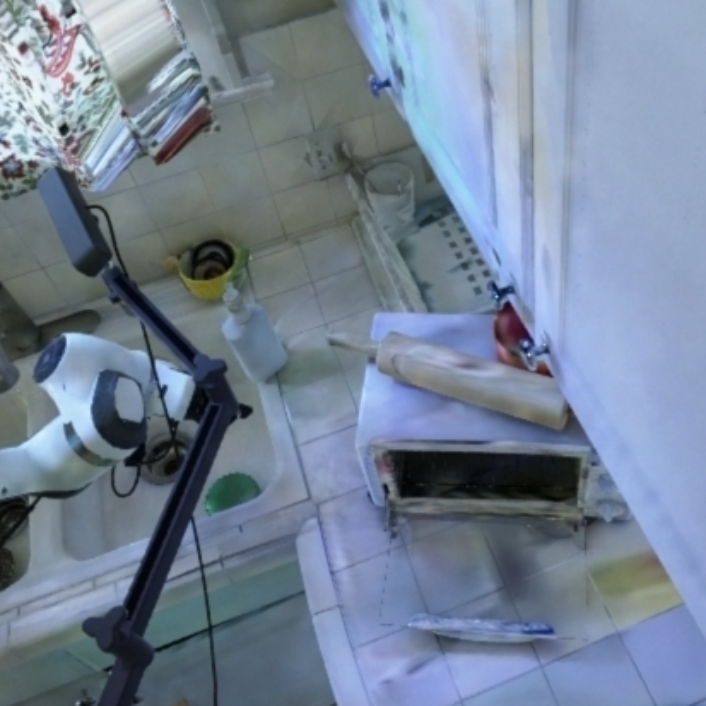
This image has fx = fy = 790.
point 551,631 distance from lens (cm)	102.7
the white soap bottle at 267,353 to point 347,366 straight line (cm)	14.0
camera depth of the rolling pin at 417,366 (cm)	104.7
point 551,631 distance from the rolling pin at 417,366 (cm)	38.1
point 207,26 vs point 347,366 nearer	point 207,26
